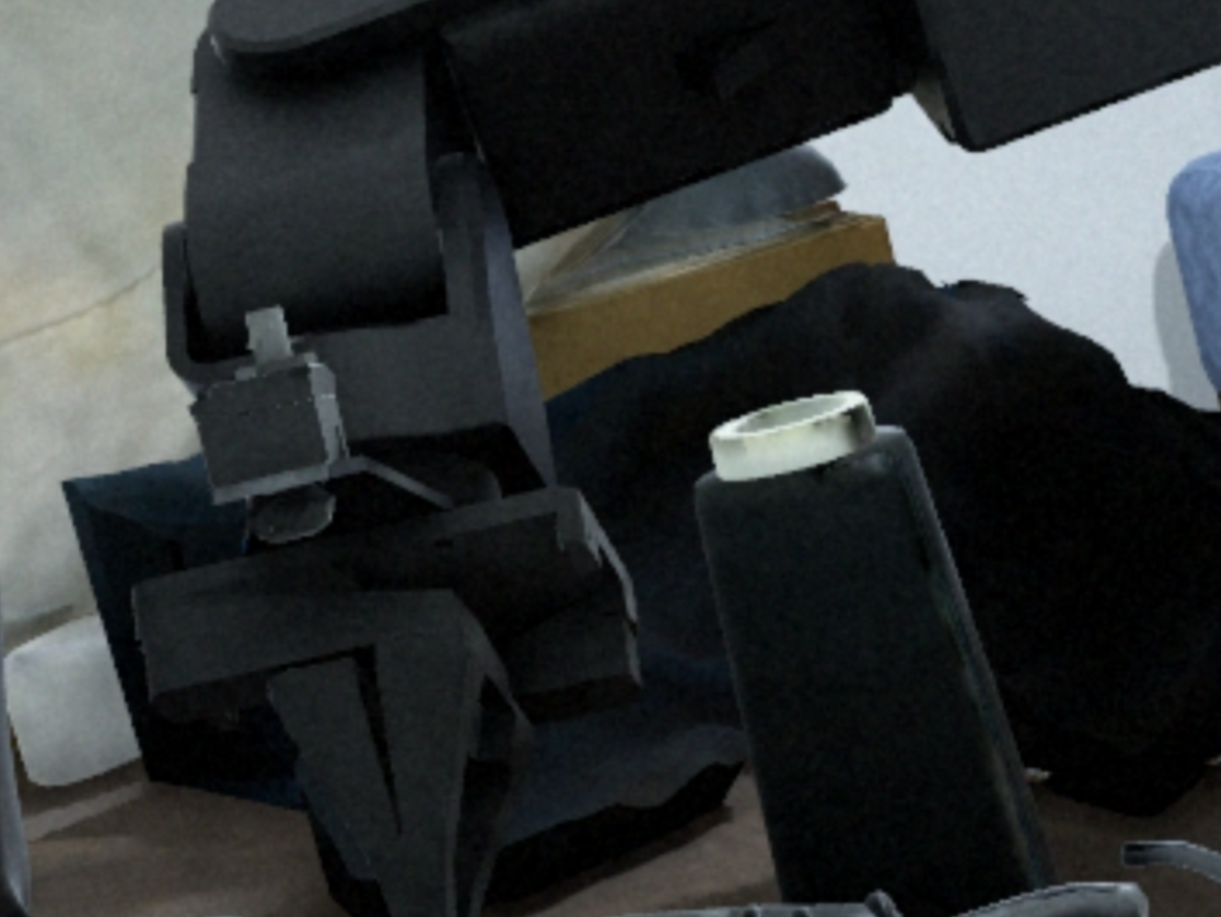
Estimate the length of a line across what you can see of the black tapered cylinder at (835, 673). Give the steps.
Physical size ≈ 5.0 cm
Endpoints: (740, 706), (975, 627)
Size in pixels = sqrt((975 - 740)^2 + (706 - 627)^2) = 248 px
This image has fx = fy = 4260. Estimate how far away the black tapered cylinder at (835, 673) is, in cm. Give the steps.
Depth = focal length * physical size / size in pixels = 4260 * 5.0 / 248 = 85.9 cm
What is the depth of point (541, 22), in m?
0.99
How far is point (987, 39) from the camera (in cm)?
98.1
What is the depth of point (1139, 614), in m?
1.00
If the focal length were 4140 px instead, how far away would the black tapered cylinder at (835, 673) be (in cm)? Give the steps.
Depth = focal length * physical size / size in pixels = 4140 * 5.0 / 248 = 83.5 cm
